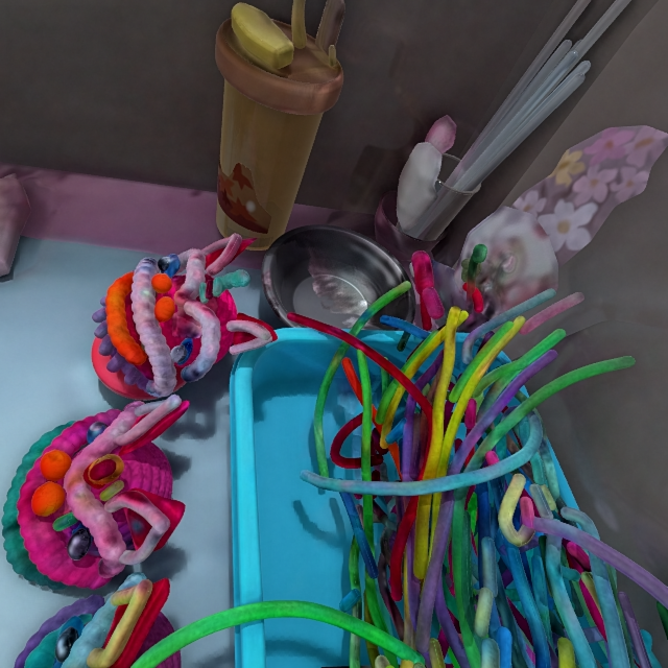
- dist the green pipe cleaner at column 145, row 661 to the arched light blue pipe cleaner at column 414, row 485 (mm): 136
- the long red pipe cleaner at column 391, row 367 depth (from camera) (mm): 252
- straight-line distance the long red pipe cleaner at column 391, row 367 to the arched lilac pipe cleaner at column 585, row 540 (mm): 134
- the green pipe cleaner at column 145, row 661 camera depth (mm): 144
